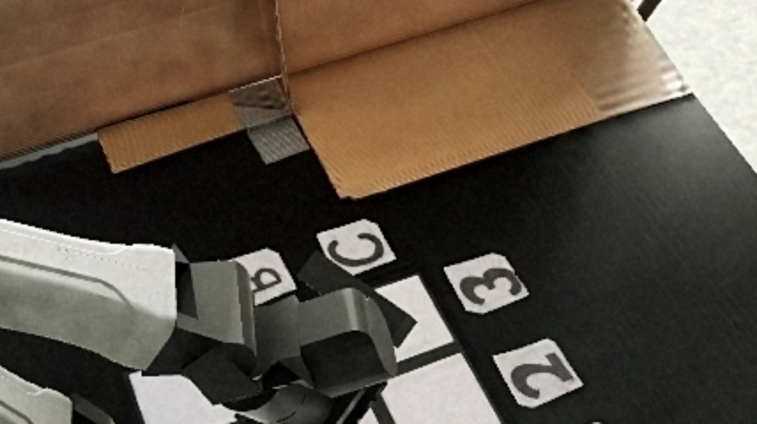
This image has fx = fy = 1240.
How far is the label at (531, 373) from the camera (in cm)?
116.1
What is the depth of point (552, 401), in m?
1.094
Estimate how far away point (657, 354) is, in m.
1.121
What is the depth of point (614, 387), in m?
1.101
